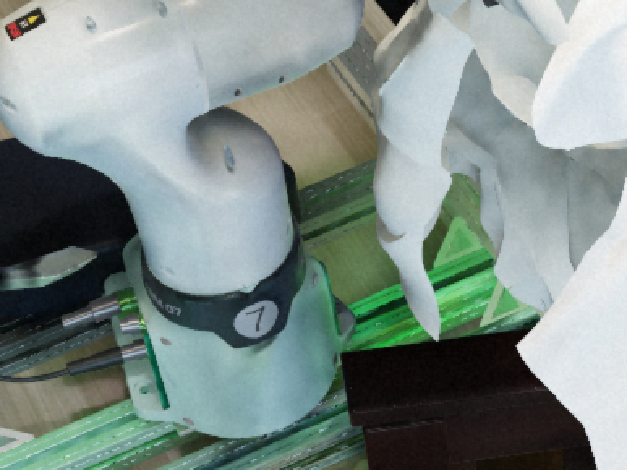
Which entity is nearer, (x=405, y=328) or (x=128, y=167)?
(x=128, y=167)

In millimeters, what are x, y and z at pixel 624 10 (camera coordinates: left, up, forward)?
(-114, 82, 778)

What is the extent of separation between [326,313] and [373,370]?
0.432 feet

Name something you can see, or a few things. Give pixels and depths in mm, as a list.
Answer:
- crumpled cloth [603, 88]: 791 mm

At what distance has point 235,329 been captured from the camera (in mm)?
1487

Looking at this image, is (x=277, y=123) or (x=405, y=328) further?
(x=277, y=123)

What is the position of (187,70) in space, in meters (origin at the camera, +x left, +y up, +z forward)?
(0.081, 0.105, 1.324)

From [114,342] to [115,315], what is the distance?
12.5cm

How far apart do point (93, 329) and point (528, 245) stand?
2.296 feet

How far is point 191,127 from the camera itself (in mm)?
1421

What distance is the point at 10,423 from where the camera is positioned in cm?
165.8

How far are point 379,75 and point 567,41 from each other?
12.1cm

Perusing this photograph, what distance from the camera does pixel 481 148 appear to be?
102.0 cm

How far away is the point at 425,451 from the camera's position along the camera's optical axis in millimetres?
1455

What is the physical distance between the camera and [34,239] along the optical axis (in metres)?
1.670

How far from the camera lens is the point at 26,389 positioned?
1682mm

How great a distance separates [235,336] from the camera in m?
1.492
